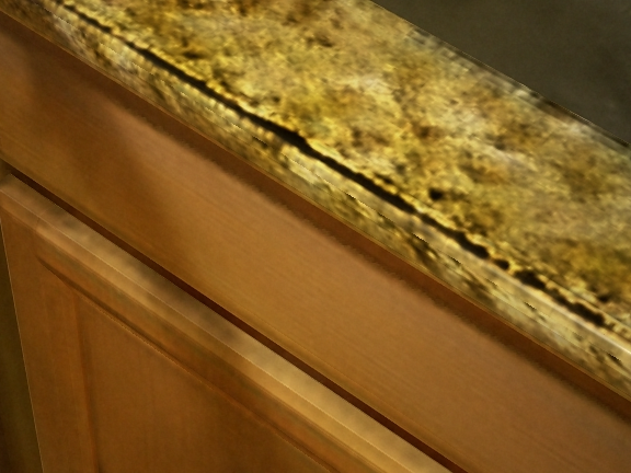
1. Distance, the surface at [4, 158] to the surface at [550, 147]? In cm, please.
35.5 cm
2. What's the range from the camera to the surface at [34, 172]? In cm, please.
87.5 cm
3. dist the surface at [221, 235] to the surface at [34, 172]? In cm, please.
14.6 cm
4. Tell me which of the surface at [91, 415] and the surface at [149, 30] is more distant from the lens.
the surface at [91, 415]
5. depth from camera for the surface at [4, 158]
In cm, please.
88.8 cm
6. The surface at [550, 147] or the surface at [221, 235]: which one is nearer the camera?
the surface at [550, 147]
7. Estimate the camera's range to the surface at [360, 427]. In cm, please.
83.7 cm
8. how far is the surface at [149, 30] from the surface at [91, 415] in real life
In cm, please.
43.4 cm
